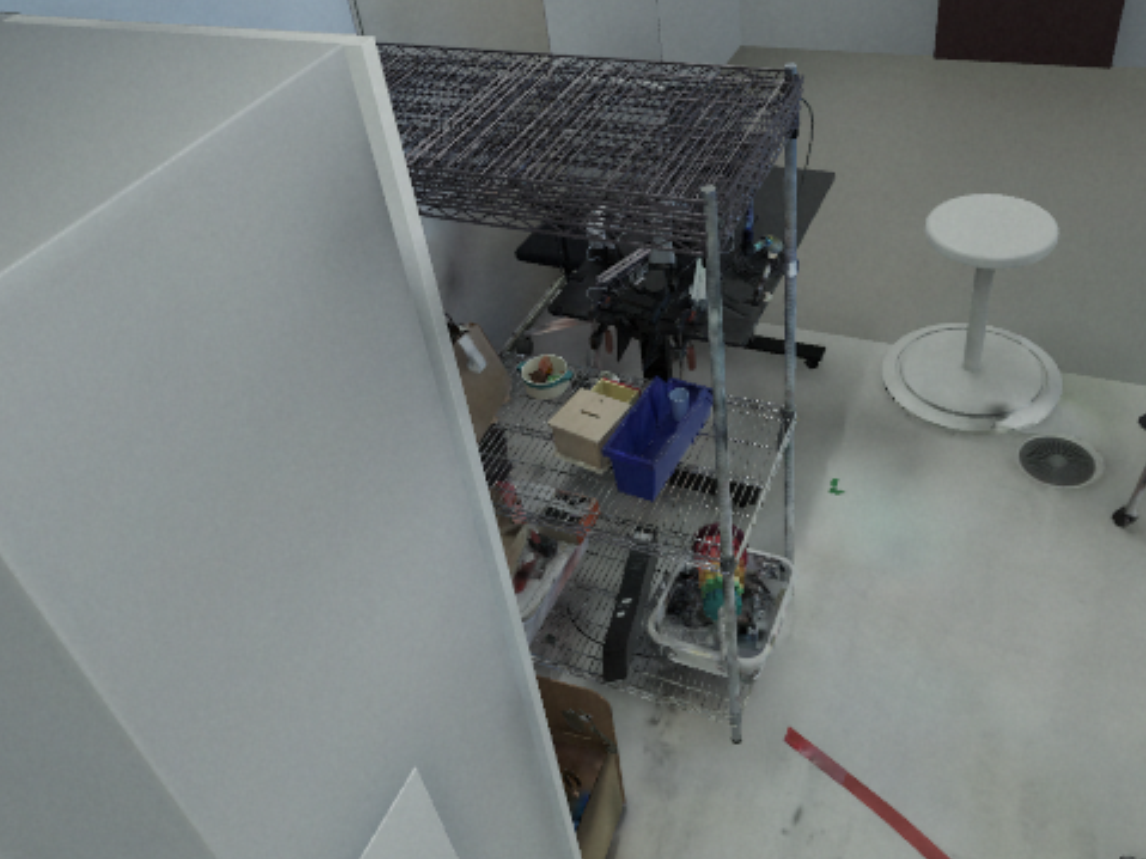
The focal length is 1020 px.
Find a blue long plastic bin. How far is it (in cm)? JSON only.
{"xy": [661, 436], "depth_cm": 253.6}
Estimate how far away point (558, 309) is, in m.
2.960
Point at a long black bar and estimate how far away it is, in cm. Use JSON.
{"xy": [620, 637], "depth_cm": 263.1}
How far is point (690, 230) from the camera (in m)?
1.702
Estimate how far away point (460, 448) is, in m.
1.216
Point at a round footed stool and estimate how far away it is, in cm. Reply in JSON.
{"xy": [1015, 393], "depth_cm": 348.0}
